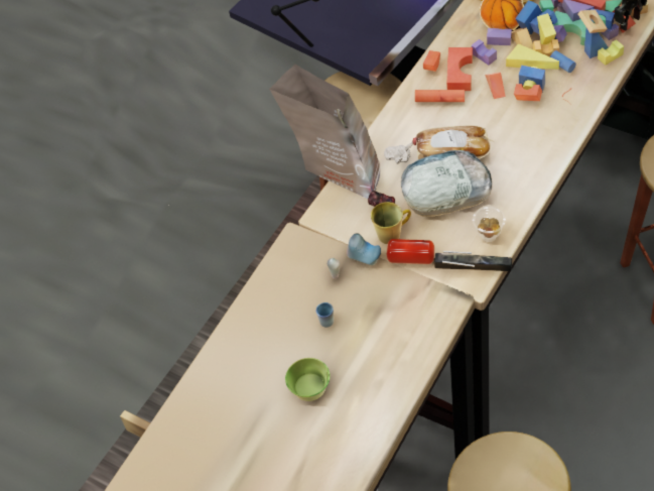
How far away does the brown paper bag at x=323, y=108 sit from the point where this was shot? Answer in a sentence. -> The camera is 3.82 m from the brown paper bag at x=323, y=108.
Ignore everything else; how wide is the large wrapped package? Tell me briefly. -> Something like 0.17 m.
At what distance from the camera does the yellow triangle block at x=519, y=59 appear? Answer in a sentence. -> Its depth is about 4.11 m.
Estimate the actual length of the brown paper bag at x=323, y=108. Tell me briefly. -> Best guess, 0.41 m.
